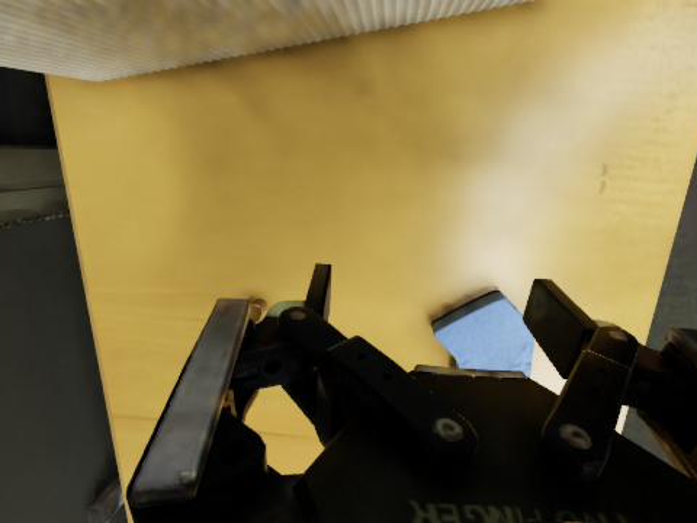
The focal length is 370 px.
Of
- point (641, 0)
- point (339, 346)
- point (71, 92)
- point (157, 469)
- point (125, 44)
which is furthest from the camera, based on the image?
point (71, 92)

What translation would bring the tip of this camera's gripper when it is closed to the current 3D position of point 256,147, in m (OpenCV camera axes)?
(-0.103, -0.091, 0.102)

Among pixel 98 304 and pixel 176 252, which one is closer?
pixel 176 252

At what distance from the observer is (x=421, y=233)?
0.276 m

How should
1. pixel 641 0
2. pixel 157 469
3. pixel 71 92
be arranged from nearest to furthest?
pixel 157 469 < pixel 641 0 < pixel 71 92

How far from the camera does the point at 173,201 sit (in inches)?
11.54

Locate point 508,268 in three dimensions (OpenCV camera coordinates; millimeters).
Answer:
(121, 5, 276)

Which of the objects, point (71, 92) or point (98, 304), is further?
point (98, 304)

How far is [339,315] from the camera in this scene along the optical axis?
30.3 cm

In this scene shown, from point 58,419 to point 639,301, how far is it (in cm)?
50.9

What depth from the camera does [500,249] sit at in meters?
0.273

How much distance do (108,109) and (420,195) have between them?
0.778 ft

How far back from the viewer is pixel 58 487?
1.188 ft

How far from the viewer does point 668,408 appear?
0.110 metres

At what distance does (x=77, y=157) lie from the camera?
0.293 m

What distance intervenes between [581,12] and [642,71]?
5.4 cm

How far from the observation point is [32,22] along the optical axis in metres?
0.158

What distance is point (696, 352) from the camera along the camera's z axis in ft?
0.335

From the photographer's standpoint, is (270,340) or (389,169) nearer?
(270,340)

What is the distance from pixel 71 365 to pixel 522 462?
426 mm

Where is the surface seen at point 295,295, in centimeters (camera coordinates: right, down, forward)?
(-4.2, 2.8, 30.3)

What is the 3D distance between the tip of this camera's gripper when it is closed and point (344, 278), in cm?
12.8

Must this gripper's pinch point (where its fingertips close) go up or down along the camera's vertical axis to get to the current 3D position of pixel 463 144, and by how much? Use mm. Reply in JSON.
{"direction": "up", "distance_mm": 89}

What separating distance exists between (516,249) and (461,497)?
23.4 cm

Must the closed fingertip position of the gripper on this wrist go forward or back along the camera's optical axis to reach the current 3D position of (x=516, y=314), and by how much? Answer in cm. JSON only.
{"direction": "forward", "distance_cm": 9.2}

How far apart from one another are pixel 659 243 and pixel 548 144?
0.109m

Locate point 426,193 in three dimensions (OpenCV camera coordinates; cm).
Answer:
(5.7, -4.9, 26.8)
